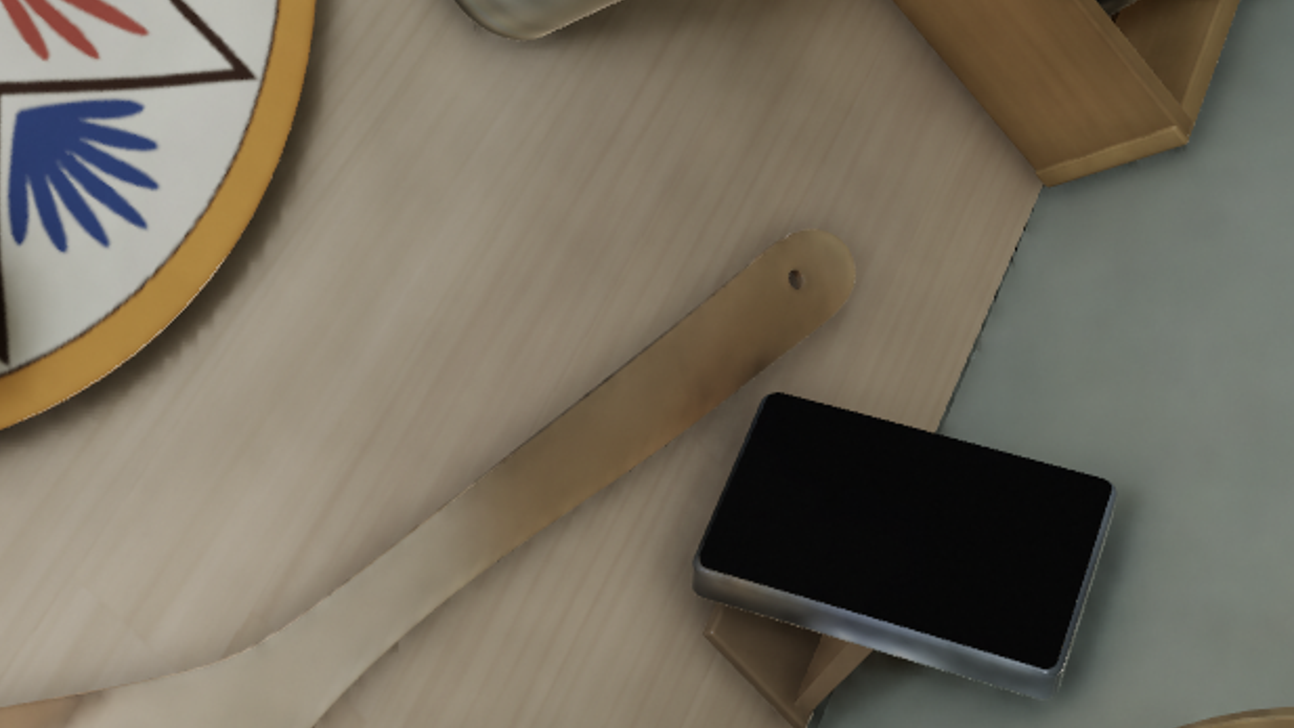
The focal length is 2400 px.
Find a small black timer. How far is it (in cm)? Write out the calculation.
Position in the image: (913, 559)
Endpoints: (702, 537), (1075, 637)
Size in pixels = √((1075 − 702)² + (637 − 537)²) = 386 px
Actual size ≈ 9.0 cm
Distance = focal length × actual size ÷ size in pixels = 2400 × 9.0 ÷ 386 = 56.0 cm
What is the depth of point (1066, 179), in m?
0.724
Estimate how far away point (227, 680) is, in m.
0.502
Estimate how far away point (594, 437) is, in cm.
58.4
